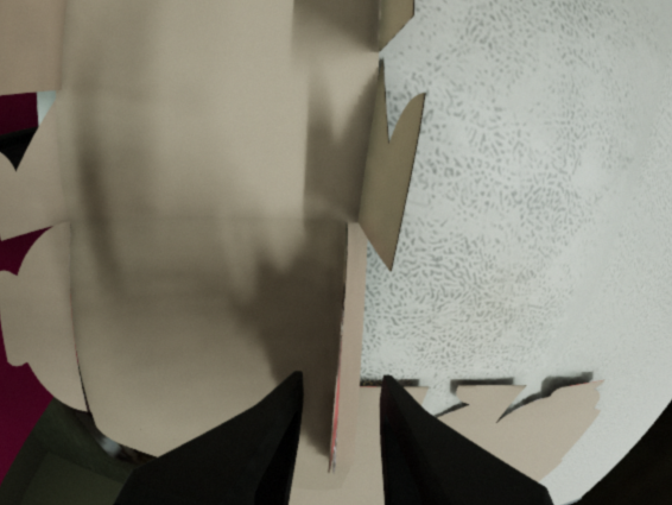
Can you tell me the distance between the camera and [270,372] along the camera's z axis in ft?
0.486

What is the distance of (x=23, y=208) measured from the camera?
0.127 m

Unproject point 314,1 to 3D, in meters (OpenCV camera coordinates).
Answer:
(-0.010, -0.113, 0.113)

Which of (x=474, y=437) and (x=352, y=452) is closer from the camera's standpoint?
(x=352, y=452)

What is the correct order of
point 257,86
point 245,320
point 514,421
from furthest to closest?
point 514,421, point 245,320, point 257,86

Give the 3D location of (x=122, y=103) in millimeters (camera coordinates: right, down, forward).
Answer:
(-107, -78, 126)

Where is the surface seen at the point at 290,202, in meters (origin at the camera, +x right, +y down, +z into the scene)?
(-0.021, -0.023, 0.146)

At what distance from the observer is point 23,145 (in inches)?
12.83

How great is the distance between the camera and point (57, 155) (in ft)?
0.433

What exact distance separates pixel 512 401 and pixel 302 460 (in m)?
0.169

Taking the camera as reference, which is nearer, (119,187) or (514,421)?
(119,187)

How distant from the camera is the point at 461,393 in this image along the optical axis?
0.655 ft

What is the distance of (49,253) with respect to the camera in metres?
0.140

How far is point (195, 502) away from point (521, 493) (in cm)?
5.2

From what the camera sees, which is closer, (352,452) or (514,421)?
(352,452)

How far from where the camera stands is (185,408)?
0.492 ft

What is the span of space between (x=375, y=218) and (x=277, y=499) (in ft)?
0.340

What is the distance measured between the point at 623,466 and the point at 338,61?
1.687m

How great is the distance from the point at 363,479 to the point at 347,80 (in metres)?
0.330

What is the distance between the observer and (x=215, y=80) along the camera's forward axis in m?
0.126

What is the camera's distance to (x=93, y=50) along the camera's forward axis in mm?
113

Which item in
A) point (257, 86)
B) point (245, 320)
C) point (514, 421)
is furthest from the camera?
point (514, 421)

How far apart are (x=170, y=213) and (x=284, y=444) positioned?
0.399ft
